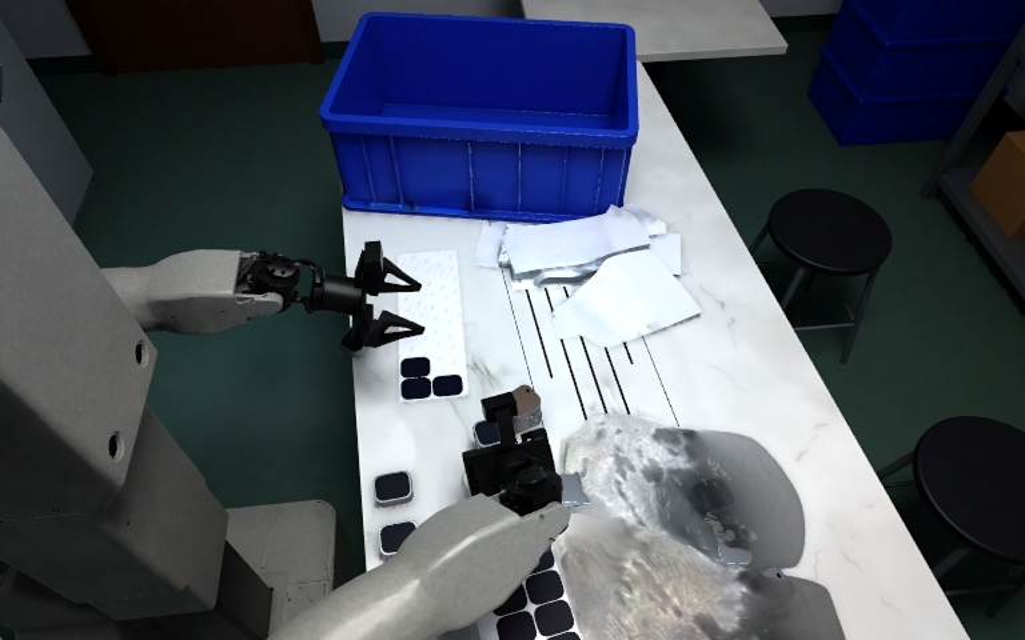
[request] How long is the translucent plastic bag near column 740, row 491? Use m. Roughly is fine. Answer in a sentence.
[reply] Taking its longest dimension, the translucent plastic bag near column 740, row 491 measures about 0.4 metres.
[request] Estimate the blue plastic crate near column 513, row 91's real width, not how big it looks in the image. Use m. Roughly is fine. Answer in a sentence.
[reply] Measured across, the blue plastic crate near column 513, row 91 comes to 0.6 metres.
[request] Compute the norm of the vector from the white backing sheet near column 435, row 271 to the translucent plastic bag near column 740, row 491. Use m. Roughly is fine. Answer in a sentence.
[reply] The estimated distance from the translucent plastic bag near column 740, row 491 to the white backing sheet near column 435, row 271 is 0.7 metres.
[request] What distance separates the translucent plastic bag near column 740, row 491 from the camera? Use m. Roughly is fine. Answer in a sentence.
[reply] The depth of the translucent plastic bag near column 740, row 491 is 1.0 metres.
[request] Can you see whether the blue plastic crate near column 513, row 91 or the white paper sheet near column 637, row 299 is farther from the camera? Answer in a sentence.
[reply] Checking the blue plastic crate near column 513, row 91 against the white paper sheet near column 637, row 299, the farther from the camera turns out to be the blue plastic crate.
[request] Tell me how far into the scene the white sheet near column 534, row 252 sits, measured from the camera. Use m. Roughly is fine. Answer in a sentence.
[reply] The estimated depth of the white sheet near column 534, row 252 from the camera is 1.3 metres.
